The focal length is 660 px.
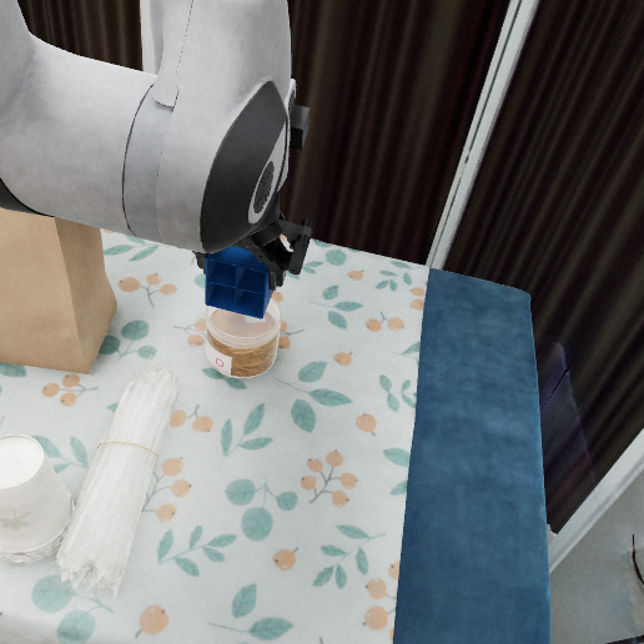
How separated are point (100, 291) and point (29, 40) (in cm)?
40.1

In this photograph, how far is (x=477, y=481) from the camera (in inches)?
27.13

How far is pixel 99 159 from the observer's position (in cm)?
36.1

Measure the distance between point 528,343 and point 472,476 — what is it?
238 mm

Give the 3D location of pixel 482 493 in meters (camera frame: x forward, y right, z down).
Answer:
(0.679, 0.168, 0.180)

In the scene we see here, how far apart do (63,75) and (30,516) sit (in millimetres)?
349

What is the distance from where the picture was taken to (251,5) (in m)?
0.366

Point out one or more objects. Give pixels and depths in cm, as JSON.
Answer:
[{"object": "round clear tub", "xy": [239, 357], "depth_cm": 71.8}]

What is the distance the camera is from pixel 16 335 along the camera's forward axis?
0.681 metres

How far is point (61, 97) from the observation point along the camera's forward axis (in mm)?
361

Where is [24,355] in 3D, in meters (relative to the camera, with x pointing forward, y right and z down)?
(0.704, -0.318, 0.036)

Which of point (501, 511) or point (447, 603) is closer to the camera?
point (447, 603)

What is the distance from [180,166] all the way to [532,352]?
0.611 meters

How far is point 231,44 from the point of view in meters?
0.367

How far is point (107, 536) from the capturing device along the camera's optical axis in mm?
557

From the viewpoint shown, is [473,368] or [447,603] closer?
[447,603]

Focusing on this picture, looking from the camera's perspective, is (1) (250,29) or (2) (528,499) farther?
(2) (528,499)

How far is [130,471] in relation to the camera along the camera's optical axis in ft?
1.981
